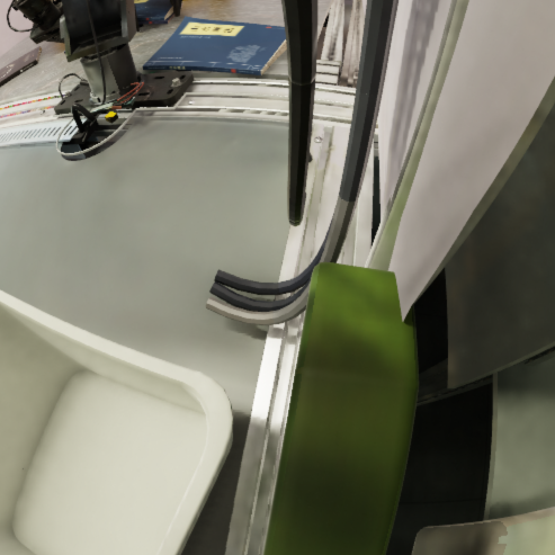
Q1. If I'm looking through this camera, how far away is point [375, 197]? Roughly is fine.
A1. 121 cm

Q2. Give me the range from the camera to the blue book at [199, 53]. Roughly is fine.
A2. 35 cm

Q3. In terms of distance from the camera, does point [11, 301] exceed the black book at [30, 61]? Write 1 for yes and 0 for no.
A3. 0

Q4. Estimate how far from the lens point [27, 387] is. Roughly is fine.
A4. 15 cm

